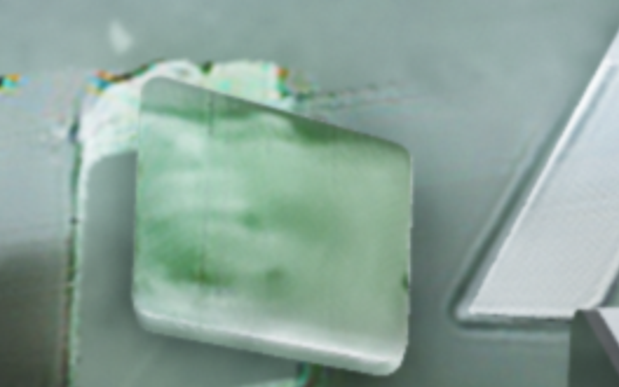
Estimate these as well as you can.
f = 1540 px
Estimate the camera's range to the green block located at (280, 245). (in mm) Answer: Close to 218 millimetres.
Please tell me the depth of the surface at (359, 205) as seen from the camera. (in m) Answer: 0.221 metres from the camera.
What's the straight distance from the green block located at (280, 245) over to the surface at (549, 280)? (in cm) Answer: Roughly 4.1 centimetres.
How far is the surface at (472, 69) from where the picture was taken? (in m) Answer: Close to 0.244 metres.
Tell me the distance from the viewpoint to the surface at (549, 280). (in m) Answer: 0.229 metres from the camera.
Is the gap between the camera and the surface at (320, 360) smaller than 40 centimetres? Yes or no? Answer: yes
